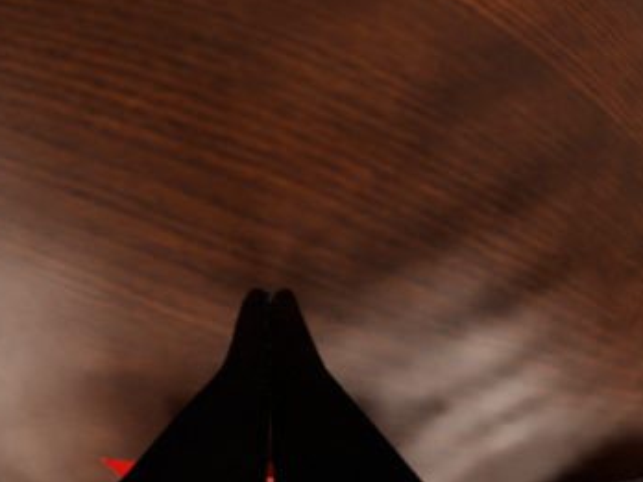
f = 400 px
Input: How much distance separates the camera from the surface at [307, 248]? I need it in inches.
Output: The depth is 3.8 in.
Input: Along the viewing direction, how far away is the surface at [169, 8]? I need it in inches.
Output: That's 2.8 in.
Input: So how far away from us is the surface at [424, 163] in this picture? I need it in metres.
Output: It's roughly 0.092 m from the lens.
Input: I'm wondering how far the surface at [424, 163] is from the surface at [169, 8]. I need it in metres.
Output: About 0.067 m.
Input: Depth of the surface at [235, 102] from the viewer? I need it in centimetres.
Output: 8.1 cm or so.
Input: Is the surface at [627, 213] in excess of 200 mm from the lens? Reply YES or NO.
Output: NO
